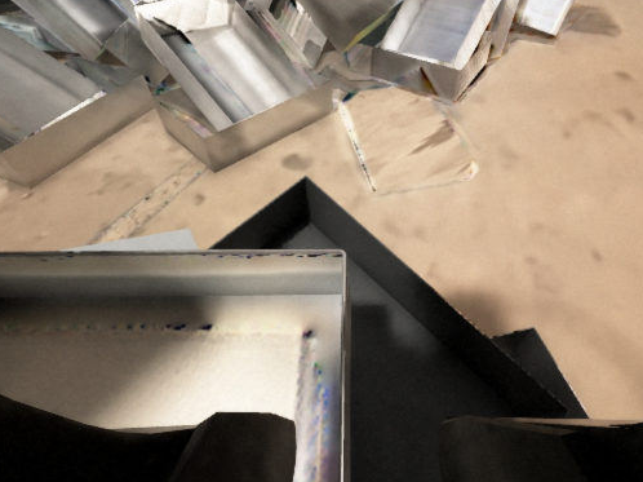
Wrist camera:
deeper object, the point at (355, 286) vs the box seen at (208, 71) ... The box seen at (208, 71)
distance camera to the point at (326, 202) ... 9.0 inches
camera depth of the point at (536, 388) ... 7.5 inches
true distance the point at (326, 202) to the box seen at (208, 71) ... 15.2 inches
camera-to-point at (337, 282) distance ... 6.1 inches
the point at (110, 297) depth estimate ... 7.2 inches
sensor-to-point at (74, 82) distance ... 19.9 inches
